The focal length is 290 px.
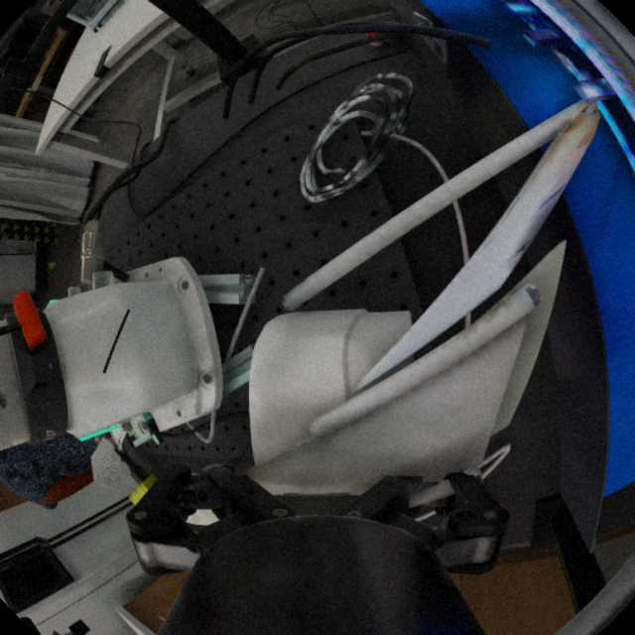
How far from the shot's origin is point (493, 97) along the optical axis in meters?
0.118

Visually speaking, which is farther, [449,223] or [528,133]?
[449,223]

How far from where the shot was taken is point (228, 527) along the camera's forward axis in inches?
3.18

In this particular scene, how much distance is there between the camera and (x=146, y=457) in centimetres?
37.7

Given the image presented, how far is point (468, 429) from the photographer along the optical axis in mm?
109

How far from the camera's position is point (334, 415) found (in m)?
0.125

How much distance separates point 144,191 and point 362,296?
0.336m

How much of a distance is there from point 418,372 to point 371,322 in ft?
0.129

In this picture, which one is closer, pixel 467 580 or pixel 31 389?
pixel 31 389

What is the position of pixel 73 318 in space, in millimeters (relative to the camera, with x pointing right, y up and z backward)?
(-188, -1, -170)

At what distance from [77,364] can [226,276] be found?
0.471 feet

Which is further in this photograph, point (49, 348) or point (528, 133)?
point (49, 348)

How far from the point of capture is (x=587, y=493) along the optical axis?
116 millimetres

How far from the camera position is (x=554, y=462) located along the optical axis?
0.589 ft

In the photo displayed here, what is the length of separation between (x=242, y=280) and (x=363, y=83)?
0.205 meters

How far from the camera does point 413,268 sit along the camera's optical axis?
0.220 metres

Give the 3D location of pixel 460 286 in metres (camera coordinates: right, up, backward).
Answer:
(0.061, 0.013, -0.114)
